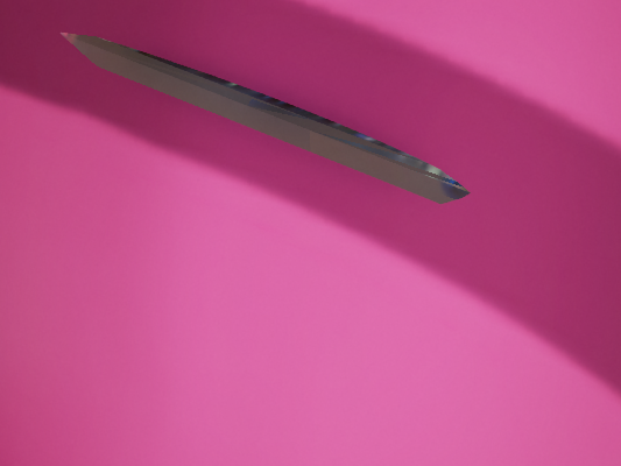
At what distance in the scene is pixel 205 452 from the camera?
30.8 cm

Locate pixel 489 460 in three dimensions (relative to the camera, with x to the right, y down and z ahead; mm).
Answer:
(25, 31, 253)

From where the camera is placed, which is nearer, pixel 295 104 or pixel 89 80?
pixel 295 104

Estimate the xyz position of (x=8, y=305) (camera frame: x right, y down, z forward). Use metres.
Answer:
(-0.057, 0.014, 0.347)

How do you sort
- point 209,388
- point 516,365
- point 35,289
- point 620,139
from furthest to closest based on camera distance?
point 35,289, point 209,388, point 516,365, point 620,139

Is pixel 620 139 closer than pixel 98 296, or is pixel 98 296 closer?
pixel 620 139

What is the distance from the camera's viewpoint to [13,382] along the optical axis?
35.0cm

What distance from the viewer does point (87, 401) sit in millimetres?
332

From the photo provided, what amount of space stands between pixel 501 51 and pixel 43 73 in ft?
0.37

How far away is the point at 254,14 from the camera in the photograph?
0.935 feet

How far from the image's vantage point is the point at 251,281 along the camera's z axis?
0.29 m

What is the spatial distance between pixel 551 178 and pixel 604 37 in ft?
0.07

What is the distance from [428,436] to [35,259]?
102 mm

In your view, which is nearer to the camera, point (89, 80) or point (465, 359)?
point (465, 359)

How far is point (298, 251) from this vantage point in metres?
0.28

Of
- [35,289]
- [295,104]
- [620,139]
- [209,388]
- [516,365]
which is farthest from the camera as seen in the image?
[35,289]

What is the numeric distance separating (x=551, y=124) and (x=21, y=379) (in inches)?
5.88

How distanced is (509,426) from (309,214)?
0.165 feet

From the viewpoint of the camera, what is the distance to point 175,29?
300mm

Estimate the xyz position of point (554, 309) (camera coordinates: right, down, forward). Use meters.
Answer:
(0.031, 0.010, 0.236)

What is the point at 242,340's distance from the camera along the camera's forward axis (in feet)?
0.97

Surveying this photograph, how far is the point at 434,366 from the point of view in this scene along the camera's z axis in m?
0.26

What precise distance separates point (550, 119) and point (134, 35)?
0.321 feet
